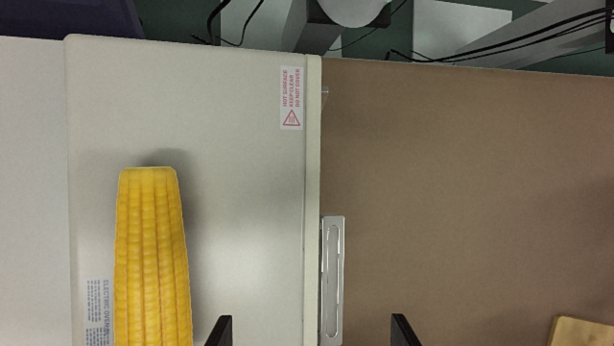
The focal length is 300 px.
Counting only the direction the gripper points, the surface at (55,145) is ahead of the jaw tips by 23.3 cm.
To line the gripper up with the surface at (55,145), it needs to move 34.0 cm to the left.
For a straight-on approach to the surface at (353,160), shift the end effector 7.4 cm to the right and 8.1 cm up.
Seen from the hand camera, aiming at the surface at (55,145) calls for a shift up.
